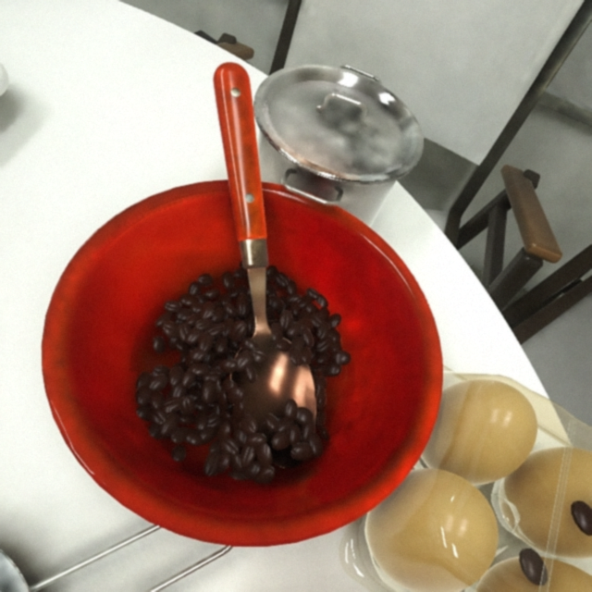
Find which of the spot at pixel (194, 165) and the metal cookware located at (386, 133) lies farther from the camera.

The spot at pixel (194, 165)

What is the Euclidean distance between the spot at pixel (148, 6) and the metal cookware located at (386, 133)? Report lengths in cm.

94.8 centimeters

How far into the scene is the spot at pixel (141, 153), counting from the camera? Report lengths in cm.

29.4 centimeters

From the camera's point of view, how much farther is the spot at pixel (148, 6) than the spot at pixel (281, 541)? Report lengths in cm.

80.3 centimeters

